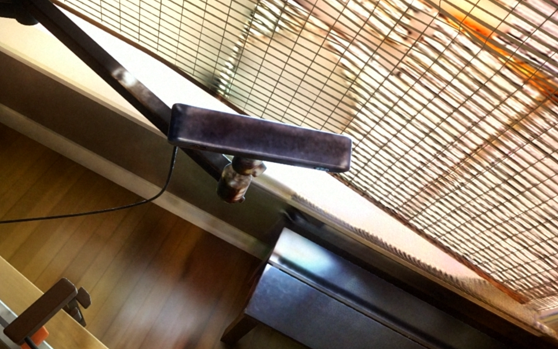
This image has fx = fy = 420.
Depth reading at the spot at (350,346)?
1.14 m
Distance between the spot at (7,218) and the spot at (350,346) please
1.22 m
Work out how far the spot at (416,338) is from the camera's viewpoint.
1.22 m
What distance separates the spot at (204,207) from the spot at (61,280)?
0.91 m
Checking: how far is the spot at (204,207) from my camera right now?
1.55 m
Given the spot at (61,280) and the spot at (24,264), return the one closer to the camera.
The spot at (61,280)
